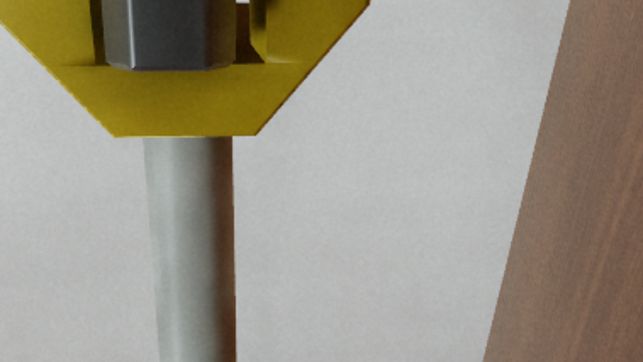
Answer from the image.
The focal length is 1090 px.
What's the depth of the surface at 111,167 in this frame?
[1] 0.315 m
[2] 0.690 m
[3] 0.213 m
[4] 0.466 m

[4]

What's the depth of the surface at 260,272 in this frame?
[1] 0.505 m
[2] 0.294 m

[1]

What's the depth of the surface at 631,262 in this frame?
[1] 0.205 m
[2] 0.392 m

[2]

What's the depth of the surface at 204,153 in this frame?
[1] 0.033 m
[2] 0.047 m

[2]

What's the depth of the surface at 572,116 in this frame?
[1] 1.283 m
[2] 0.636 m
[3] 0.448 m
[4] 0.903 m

[3]

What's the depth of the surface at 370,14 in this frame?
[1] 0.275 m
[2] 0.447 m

[2]

